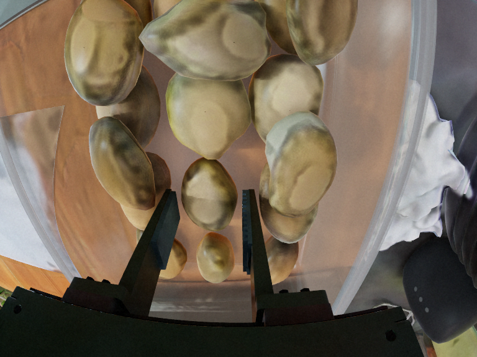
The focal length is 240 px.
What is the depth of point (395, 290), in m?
0.31
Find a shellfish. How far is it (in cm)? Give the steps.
Position in the image: (205, 178)
Endpoints: (181, 188), (237, 200)
Size in the image = sqrt((237 - 181)**2 + (200 - 188)**2) = 57 px
Actual size ~ 3.5 cm
Depth = focal length * actual size / size in the image = 240 * 3.5 / 57 = 14.7 cm
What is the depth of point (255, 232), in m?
0.12
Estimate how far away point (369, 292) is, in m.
0.30
